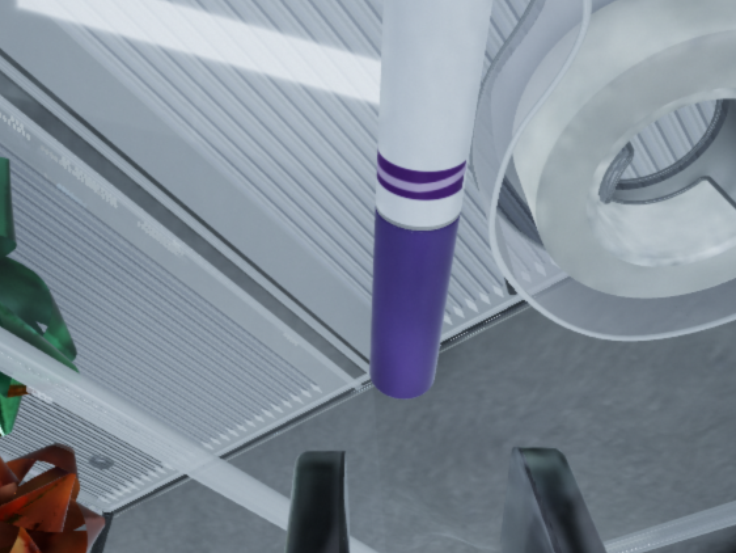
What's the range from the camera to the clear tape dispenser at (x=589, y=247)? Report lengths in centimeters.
Maybe 9.5 cm.
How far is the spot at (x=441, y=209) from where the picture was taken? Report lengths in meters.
Approximately 0.099 m.
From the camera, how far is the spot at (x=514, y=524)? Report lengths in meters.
0.086 m, roughly.
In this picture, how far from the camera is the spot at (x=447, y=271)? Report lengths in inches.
The depth is 4.3 in.
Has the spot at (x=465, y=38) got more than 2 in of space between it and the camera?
yes
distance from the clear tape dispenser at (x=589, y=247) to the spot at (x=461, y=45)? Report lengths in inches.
Approximately 1.4 in.
